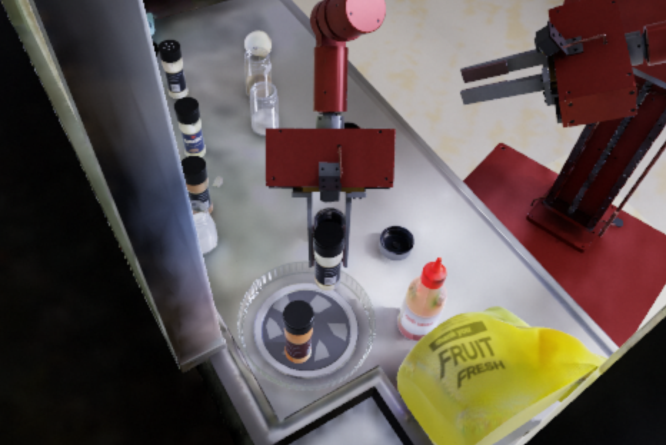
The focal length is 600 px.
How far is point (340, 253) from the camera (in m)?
0.783
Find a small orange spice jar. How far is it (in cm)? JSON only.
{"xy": [299, 352], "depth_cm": 82.8}
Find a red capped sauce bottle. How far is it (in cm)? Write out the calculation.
Location: (429, 309)
Opposite edges: (401, 303), (440, 316)
Apparent size = sqrt((440 - 401)^2 + (316 - 303)^2) = 41 px
Physical size: about 5.6 cm
Depth = focal length * physical size / apparent size = 600 * 5.6 / 41 = 82.0 cm
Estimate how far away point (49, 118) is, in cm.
219.9
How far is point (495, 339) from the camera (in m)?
0.692
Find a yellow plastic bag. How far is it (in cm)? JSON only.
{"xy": [489, 394], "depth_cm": 64.4}
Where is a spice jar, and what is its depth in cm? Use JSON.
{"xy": [332, 265], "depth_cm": 79.0}
